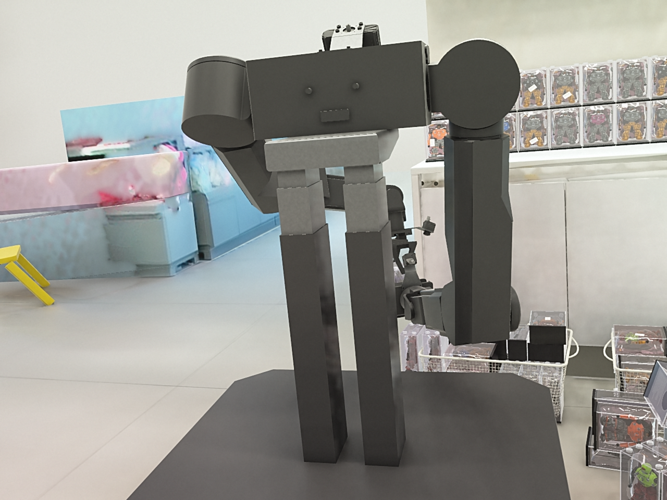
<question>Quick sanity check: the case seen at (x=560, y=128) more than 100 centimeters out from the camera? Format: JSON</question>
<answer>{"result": true}</answer>
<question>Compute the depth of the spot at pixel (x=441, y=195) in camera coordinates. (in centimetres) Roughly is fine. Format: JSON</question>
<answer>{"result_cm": 171}</answer>
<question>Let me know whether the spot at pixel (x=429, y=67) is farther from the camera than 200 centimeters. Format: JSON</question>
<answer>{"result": false}</answer>
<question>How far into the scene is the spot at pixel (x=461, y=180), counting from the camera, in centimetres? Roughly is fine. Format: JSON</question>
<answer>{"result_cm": 93}</answer>
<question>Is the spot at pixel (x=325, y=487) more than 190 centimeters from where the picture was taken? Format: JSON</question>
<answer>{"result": false}</answer>
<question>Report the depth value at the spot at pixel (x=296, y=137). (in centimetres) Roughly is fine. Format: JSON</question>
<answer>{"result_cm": 93}</answer>
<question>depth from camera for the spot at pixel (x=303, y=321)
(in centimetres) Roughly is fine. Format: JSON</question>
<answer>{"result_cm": 91}</answer>
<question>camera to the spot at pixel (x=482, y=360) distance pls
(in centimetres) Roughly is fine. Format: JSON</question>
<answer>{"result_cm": 151}</answer>
